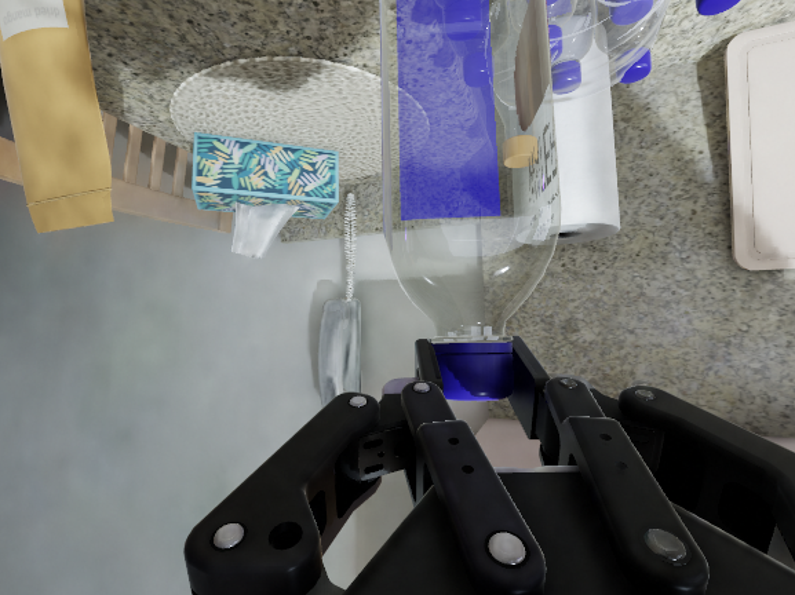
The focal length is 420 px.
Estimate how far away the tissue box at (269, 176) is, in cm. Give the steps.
Physical size ≈ 22.7 cm
Edges: (193, 170), (338, 182)
Apparent size = √((338 − 193)² + (182 − 170)²) = 145 px
Distance from the camera = focal length × physical size / apparent size = 420 × 22.7 / 145 = 65.8 cm
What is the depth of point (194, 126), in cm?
63.2
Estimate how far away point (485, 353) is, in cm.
14.4
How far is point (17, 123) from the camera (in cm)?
36.8
